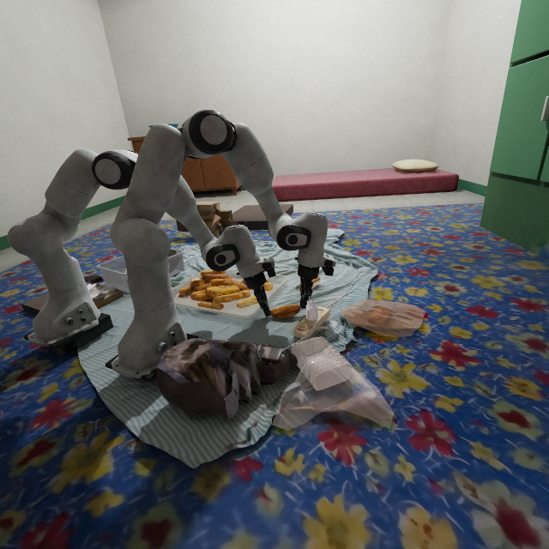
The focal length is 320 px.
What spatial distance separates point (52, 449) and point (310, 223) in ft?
2.916

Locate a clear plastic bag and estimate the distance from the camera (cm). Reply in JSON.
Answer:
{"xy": [310, 387], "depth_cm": 78.1}

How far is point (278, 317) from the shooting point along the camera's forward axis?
1161 millimetres

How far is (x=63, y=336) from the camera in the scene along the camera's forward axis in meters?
1.033

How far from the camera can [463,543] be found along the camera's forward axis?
1.662ft

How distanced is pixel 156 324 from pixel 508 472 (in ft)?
2.793

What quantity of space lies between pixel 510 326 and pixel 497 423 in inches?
17.97

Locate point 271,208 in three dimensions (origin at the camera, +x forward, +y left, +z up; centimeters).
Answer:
(107.4, 1.0, 22.5)

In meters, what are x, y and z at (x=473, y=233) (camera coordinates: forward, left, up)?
(1.921, -1.204, 0.247)

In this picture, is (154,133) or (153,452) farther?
(154,133)

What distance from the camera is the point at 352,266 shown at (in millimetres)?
1547

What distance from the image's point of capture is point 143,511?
0.586 m

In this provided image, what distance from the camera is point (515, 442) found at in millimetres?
659

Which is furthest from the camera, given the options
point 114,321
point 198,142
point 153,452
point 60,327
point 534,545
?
point 114,321

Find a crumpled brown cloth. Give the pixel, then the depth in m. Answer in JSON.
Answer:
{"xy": [232, 376], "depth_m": 0.752}

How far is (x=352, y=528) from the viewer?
1.760ft

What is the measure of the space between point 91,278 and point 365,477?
1.562 meters

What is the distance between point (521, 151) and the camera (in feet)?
5.315

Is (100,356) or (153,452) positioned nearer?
(153,452)
